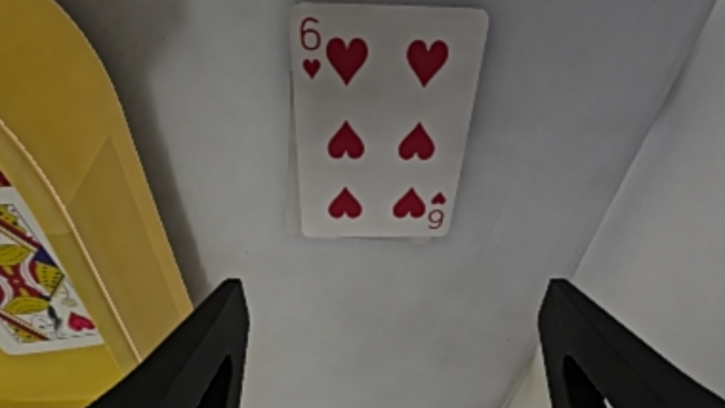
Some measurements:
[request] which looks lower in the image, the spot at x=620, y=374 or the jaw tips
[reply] The spot at x=620, y=374
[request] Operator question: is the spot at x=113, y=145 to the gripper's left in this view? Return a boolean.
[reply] True
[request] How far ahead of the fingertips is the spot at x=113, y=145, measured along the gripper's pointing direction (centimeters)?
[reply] 4.6
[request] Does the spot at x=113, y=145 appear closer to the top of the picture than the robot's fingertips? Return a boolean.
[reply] True
